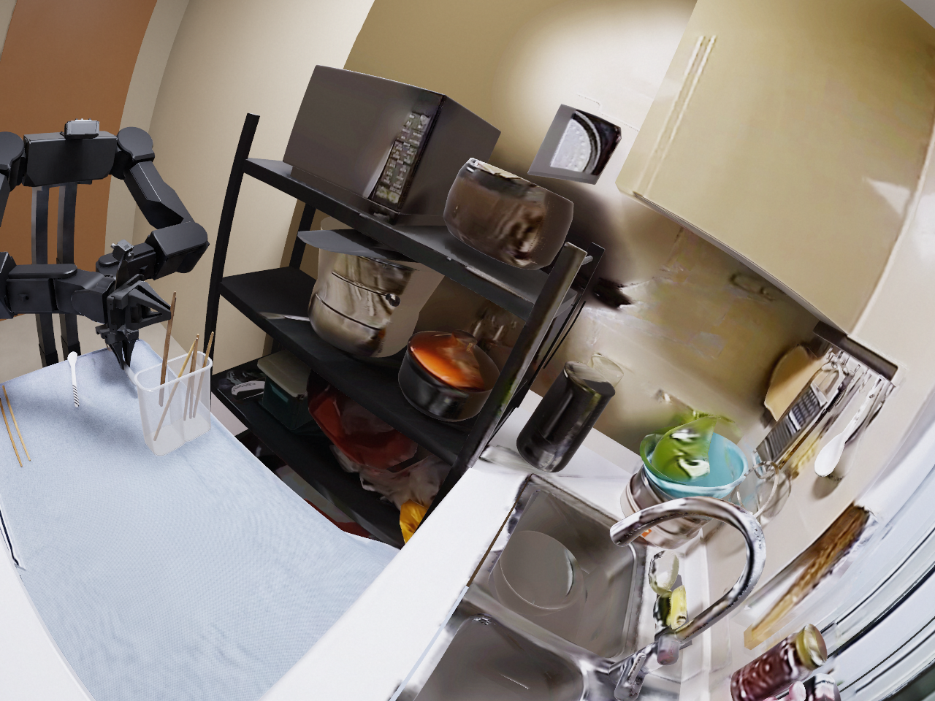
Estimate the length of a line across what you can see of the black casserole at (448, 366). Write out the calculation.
Real span ≈ 22.1 cm
Edges: (425, 413), (466, 331)
Apparent span = √((466 − 425)² + (413 − 331)²) = 92 px
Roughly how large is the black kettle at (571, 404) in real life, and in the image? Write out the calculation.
Real span ≈ 28.0 cm
Edges: (532, 465), (595, 370)
Apparent span = √((595 − 532)² + (465 − 370)²) = 114 px
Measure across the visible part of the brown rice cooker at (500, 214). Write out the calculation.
Real span ≈ 25.1 cm
Edges: (449, 192), (563, 243)
Apparent span = √((563 − 449)² + (243 − 192)²) = 125 px
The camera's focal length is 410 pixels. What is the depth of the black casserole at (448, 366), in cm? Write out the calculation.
Distance = focal length × real span / apparent span = 410 × 22.1 / 92 = 98.5 cm
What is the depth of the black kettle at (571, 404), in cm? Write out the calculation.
Distance = focal length × real span / apparent span = 410 × 28.0 / 114 = 100.7 cm
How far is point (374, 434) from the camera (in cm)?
112.6
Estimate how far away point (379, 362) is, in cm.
110.8
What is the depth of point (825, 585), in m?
0.400
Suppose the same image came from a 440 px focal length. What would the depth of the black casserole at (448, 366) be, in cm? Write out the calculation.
Distance = focal length × real span / apparent span = 440 × 22.1 / 92 = 105.7 cm
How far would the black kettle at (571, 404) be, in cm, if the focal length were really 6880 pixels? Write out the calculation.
Distance = focal length × real span / apparent span = 6880 × 28.0 / 114 = 1689.8 cm
